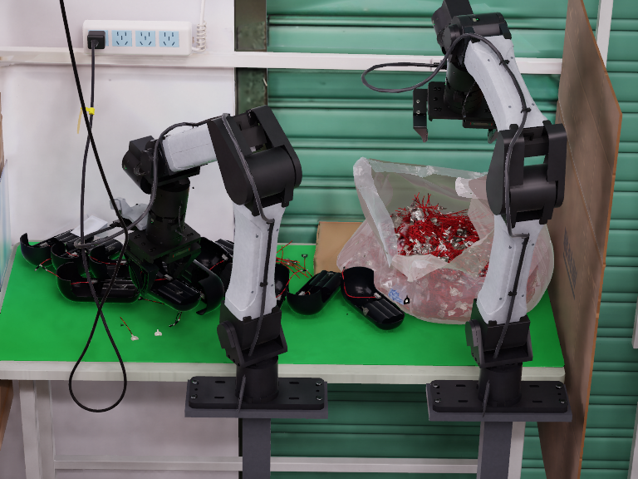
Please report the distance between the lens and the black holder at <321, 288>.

~2.89 m.

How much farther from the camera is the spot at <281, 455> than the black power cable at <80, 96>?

~1.08 m.

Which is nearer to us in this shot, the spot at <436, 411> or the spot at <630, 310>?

The spot at <436, 411>.

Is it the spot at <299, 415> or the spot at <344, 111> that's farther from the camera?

The spot at <344, 111>.

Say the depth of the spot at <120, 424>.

~3.30 m.

